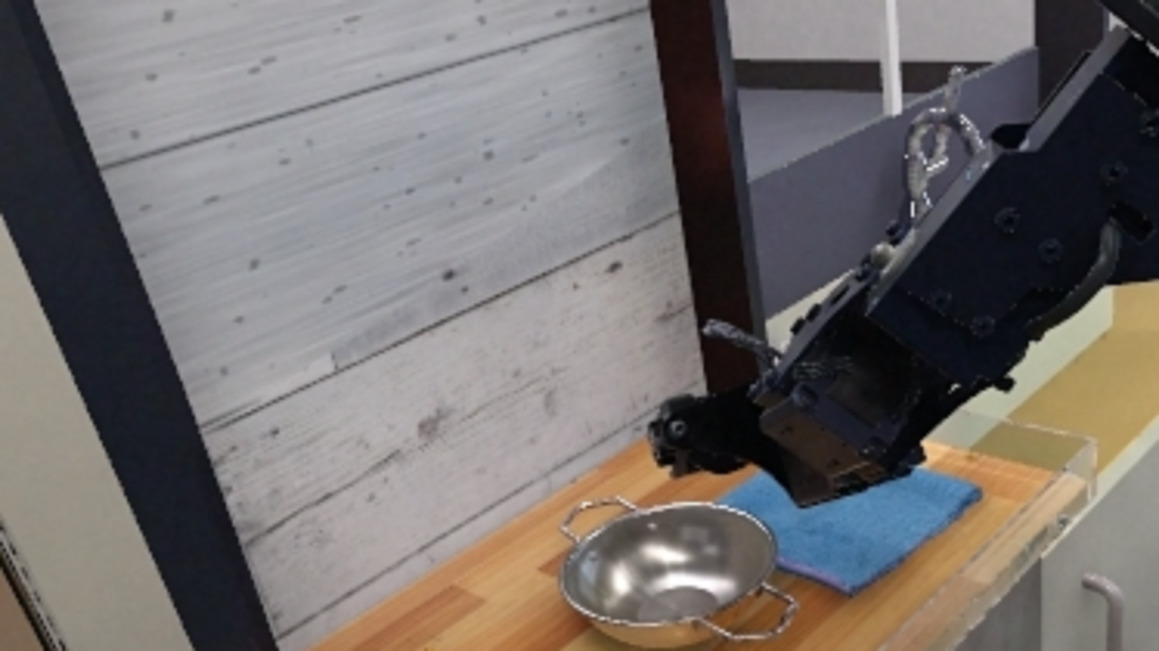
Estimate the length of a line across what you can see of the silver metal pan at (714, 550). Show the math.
True size ≈ 9.4 cm
Edge pixels: (560, 571), (770, 571)
Size in the image = 770 - 560 = 210 px
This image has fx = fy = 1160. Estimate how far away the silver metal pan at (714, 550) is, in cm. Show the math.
Distance = focal length · true size / size in the image = 1160 · 9.4 / 210 = 51.9 cm
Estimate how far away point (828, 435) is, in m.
0.31
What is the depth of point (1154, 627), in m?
0.83
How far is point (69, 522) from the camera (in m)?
0.98
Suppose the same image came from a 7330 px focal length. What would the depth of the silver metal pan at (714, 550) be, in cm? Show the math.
Distance = focal length · true size / size in the image = 7330 · 9.4 / 210 = 328.1 cm
